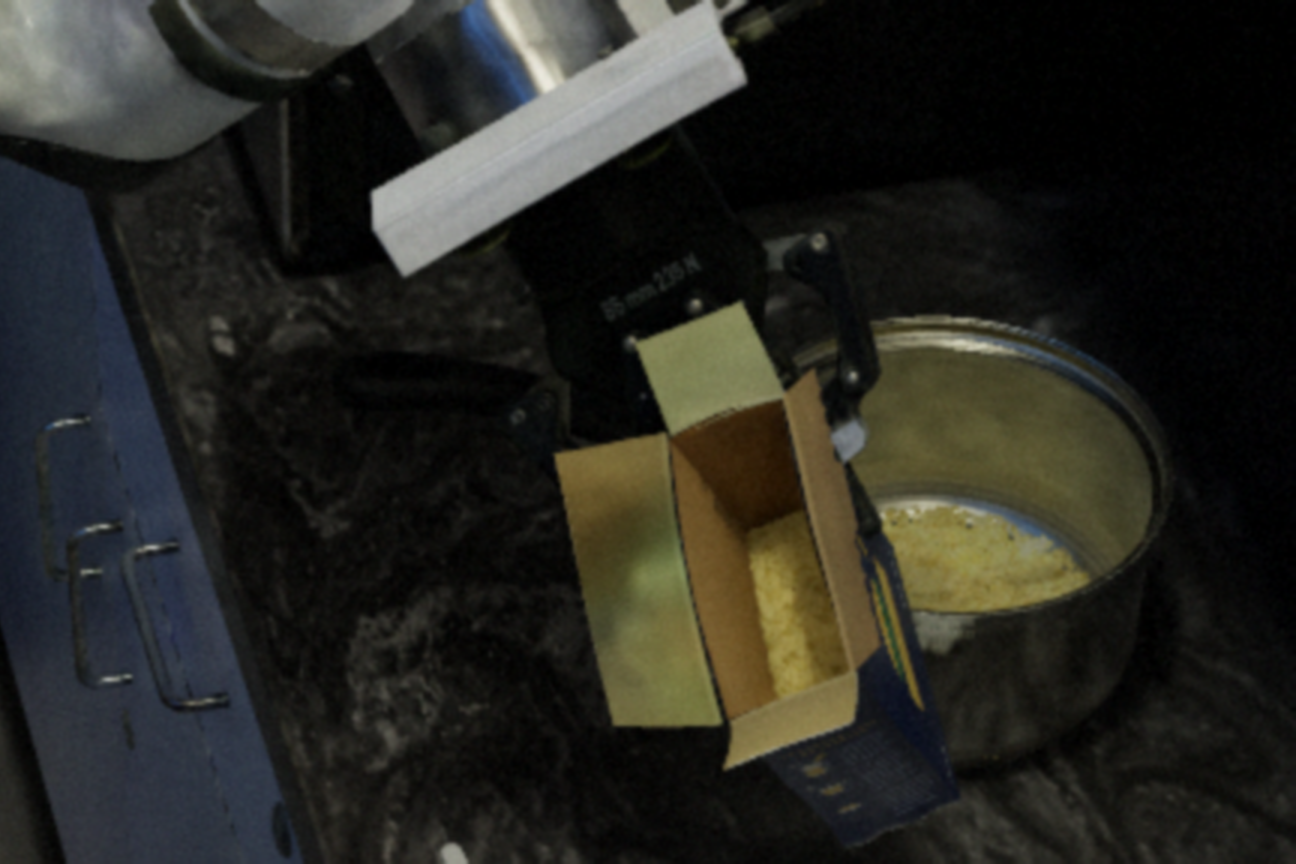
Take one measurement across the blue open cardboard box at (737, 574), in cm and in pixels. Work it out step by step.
True size ≈ 16.2 cm
Edges: (672, 330), (796, 794)
Size in pixels = √((796 - 672)² + (794 - 330)²) = 480 px
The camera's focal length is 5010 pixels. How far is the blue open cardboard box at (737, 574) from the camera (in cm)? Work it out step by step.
Distance = focal length × true size / size in pixels = 5010 × 16.2 / 480 = 169.1 cm
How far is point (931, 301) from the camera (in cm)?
216.6
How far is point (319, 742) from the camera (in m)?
1.960
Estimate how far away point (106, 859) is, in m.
2.764
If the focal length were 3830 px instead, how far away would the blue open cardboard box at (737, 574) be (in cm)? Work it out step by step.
Distance = focal length × true size / size in pixels = 3830 × 16.2 / 480 = 129.3 cm
